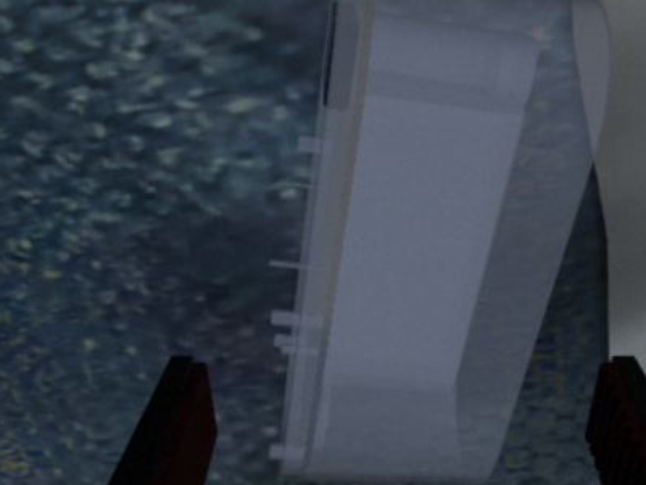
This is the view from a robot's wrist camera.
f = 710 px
Query: Relative to the hand, does the surface at <176, 82> fall on the left or right?
Result: Left
Query: So is the translucent tank @ <408, 74> closer to the fingertips, or the surface at <237, 334>?
Result: The translucent tank @ <408, 74>
Query: Along the direction of approach, how far does the surface at <176, 82> lie ahead of the tips? Round it.
Result: 9 cm
